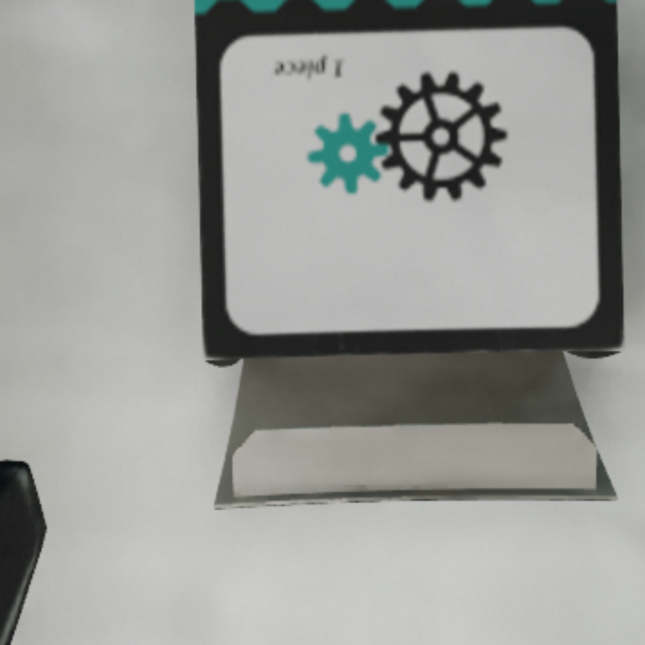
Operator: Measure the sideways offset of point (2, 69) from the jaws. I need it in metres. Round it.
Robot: left by 0.07
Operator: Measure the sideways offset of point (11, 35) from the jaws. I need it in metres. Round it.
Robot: left by 0.06
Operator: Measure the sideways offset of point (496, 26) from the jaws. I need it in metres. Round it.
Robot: right by 0.02
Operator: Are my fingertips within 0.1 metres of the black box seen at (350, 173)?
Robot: yep
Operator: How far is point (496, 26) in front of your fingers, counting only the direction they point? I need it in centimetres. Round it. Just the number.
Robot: 6
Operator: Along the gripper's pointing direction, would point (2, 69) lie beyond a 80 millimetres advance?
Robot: yep
